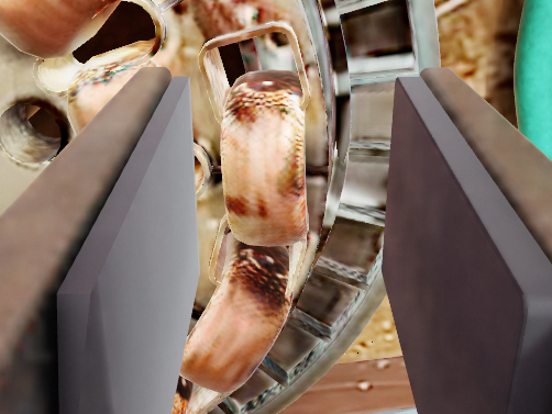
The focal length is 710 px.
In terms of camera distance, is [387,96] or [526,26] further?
[526,26]

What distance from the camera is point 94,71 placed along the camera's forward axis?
0.107m

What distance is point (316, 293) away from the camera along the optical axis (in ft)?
0.496

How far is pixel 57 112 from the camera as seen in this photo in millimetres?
112

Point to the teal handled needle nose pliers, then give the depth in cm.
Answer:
[545, 33], 15.8 cm

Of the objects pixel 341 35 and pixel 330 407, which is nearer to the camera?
pixel 341 35

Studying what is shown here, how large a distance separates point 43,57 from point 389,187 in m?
0.054

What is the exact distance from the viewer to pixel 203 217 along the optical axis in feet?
0.390

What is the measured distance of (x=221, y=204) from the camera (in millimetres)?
118

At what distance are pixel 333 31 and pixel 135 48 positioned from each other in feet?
0.113

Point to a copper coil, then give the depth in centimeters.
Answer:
(254, 114), 10.6 centimeters

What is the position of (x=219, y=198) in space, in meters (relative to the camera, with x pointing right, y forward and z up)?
(-0.009, 0.117, 0.001)

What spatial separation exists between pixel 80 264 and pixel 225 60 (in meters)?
0.135

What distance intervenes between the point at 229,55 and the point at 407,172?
10.4cm

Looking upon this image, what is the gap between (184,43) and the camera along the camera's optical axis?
107mm

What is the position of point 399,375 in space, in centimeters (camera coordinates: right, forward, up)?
(3.8, 21.7, -5.2)

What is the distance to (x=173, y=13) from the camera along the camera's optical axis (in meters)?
0.105

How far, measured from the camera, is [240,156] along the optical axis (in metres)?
0.106

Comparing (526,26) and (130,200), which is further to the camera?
(526,26)
